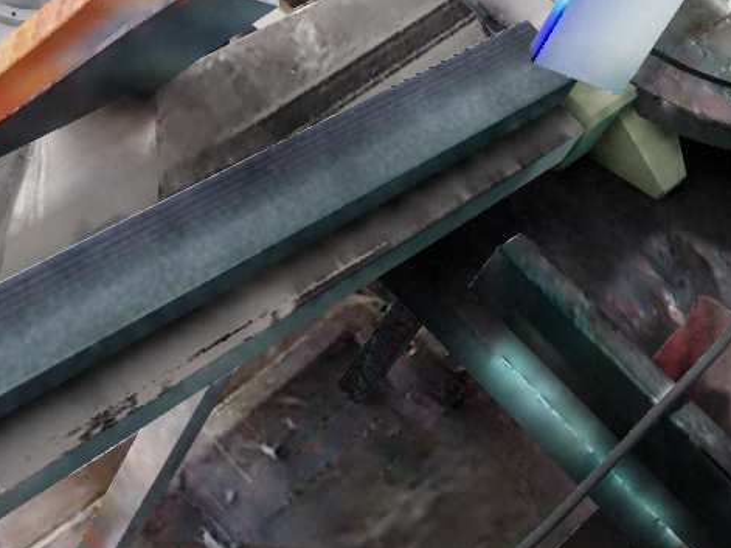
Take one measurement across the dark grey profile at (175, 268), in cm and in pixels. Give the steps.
Physical size ≈ 5.6 cm
Edges: (142, 209), (196, 306)
Size in the image = sqrt((196 - 142)^2 + (306 - 209)^2) = 111 px
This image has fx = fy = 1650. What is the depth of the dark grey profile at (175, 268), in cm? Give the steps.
Depth = focal length * physical size / size in the image = 1650 * 5.6 / 111 = 83.2 cm
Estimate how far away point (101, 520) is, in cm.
151.9
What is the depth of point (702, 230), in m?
1.13
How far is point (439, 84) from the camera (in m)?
0.99
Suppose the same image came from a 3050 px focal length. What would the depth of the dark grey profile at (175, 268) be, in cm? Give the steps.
Depth = focal length * physical size / size in the image = 3050 * 5.6 / 111 = 153.9 cm
